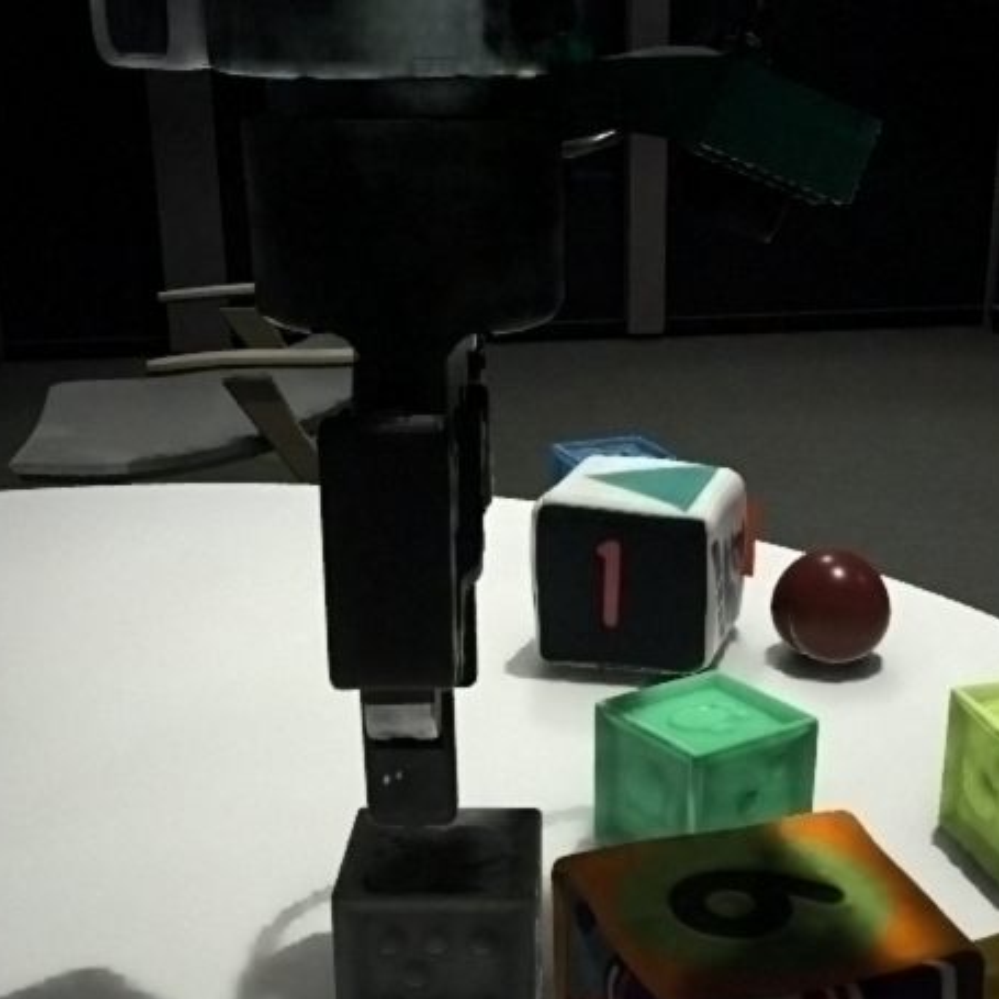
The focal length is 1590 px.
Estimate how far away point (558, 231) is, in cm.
37.4
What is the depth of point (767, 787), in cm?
53.2
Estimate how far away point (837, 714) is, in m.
0.67
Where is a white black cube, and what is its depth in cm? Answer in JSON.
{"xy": [666, 596], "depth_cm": 68.4}
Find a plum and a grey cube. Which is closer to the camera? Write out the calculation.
Plum: pixel (820, 585), depth: about 69.7 cm
Grey cube: pixel (446, 903), depth: about 41.9 cm
Comparison: 41.9 < 69.7
Closer to the camera: grey cube
